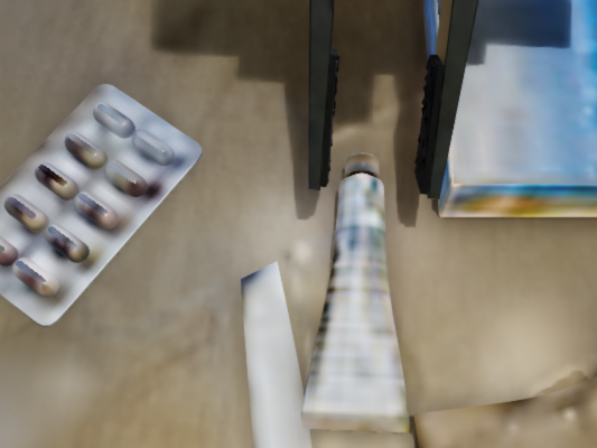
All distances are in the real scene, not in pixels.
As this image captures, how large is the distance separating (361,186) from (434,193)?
32mm

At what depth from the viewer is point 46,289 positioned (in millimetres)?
275

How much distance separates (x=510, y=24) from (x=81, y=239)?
0.185 meters

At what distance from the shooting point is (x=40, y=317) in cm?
27.6

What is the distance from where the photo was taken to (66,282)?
281 millimetres

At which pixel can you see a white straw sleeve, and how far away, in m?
(277, 395), 0.264 m

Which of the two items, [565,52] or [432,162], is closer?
[432,162]

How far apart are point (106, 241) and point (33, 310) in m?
0.036

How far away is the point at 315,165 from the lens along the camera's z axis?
0.254 m

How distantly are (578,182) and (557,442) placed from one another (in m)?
0.091

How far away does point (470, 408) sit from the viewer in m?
0.247

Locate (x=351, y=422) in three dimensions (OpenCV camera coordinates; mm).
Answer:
(18, 68, 259)

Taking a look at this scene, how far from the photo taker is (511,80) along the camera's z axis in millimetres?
285

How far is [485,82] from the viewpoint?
0.284 meters

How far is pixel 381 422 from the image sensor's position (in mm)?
259

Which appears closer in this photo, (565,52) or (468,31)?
(468,31)

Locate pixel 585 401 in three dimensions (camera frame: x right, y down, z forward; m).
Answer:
(0.087, 0.054, 0.230)

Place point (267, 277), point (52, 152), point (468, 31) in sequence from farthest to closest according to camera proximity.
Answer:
1. point (52, 152)
2. point (267, 277)
3. point (468, 31)

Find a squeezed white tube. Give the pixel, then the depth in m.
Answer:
(344, 393), 0.262 m
